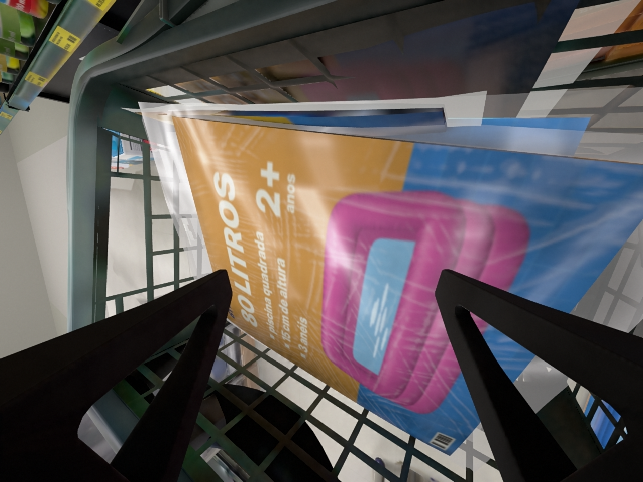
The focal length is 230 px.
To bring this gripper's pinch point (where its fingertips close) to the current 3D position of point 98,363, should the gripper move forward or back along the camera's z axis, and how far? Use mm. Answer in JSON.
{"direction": "back", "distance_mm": 57}

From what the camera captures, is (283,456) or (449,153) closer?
(449,153)

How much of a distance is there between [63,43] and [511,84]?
796 mm

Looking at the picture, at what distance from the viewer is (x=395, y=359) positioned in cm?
16.9

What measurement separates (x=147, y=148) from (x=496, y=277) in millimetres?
337

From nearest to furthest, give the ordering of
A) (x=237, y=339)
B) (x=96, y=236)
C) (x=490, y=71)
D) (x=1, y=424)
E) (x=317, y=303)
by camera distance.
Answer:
(x=1, y=424), (x=490, y=71), (x=317, y=303), (x=96, y=236), (x=237, y=339)

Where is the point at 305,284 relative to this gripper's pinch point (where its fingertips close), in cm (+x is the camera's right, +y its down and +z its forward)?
(-1.8, 1.7, 8.4)

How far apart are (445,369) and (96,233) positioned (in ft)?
1.105

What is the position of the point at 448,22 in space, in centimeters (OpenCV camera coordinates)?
(4.6, -8.0, 8.6)

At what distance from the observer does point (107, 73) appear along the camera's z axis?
7.17 inches

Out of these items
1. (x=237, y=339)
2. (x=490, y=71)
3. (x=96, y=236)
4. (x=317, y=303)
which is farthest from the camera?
(x=237, y=339)

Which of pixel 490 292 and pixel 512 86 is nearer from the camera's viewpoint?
pixel 490 292

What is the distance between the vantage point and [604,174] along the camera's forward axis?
0.086 meters

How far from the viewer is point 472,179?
0.340 feet

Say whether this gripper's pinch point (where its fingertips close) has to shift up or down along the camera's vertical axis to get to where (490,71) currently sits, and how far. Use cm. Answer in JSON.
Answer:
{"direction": "up", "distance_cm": 9.2}

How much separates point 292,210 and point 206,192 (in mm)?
97

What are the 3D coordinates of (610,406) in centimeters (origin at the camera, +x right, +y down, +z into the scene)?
(87.5, 50.3, 71.1)

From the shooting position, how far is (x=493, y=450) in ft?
0.229

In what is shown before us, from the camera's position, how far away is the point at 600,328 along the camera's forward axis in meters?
0.049

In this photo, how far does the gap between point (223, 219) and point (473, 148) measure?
18.7 centimetres

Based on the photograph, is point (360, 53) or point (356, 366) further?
point (356, 366)

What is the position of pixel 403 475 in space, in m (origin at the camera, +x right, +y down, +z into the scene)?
(0.065, 0.187, 0.187)

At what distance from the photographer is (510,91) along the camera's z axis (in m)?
0.116

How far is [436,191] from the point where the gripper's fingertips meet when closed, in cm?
6.5

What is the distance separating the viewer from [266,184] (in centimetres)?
16.2

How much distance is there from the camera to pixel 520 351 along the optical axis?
128 mm

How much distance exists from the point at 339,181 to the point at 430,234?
2.23 inches
